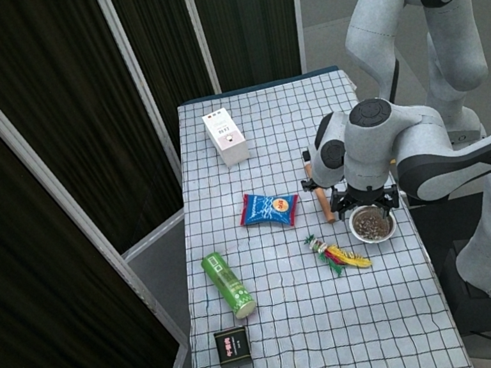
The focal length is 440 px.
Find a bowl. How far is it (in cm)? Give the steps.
Pixel: (385, 229)
Opposite edges: (350, 215), (393, 233)
Apparent size = √((393 - 350)² + (233 - 215)²) = 47 px
Physical size ≈ 13.4 cm
Distance = focal length × physical size / apparent size = 440 × 13.4 / 47 = 125.4 cm
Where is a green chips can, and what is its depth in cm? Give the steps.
Pixel: (227, 282)
Opposite edges: (209, 256), (249, 314)
Apparent size = √((249 - 209)² + (314 - 256)²) = 70 px
Physical size ≈ 20.2 cm
Distance = focal length × physical size / apparent size = 440 × 20.2 / 70 = 127.0 cm
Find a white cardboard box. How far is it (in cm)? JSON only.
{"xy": [234, 145], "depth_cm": 154.0}
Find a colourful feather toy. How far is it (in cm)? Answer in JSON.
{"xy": [335, 252], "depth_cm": 130.2}
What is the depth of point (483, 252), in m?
1.08
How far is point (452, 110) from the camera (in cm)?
135.4
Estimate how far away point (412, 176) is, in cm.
72.6
